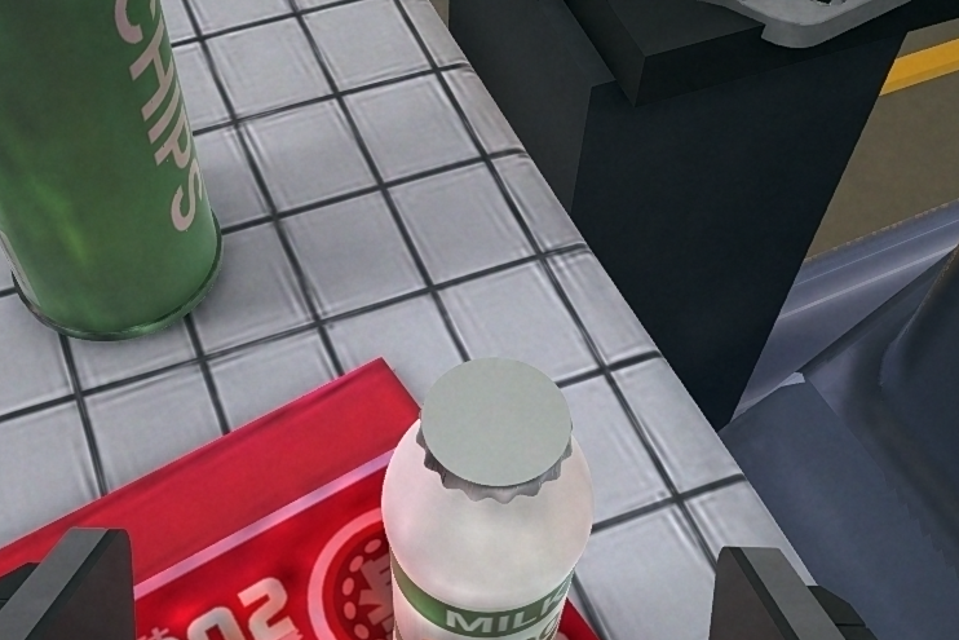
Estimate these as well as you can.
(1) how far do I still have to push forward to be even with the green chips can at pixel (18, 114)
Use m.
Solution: 0.132 metres in the pointing direction.
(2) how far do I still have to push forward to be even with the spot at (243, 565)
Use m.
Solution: 0.128 metres in the pointing direction.
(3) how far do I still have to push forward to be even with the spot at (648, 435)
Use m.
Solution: 0.171 metres in the pointing direction.
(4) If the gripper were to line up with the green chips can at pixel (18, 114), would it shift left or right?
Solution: Left, as far as I can tell.
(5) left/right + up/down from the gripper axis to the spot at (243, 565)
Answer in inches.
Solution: The gripper should go 1.9 inches to the left and 2.1 inches down.
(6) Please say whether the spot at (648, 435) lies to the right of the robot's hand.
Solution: yes
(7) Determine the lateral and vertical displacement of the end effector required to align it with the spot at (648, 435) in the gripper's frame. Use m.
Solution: The in-plane displacement from the gripper axis to the spot at (648, 435) amounts to 0.063 metres to the right and 0.031 metres down.
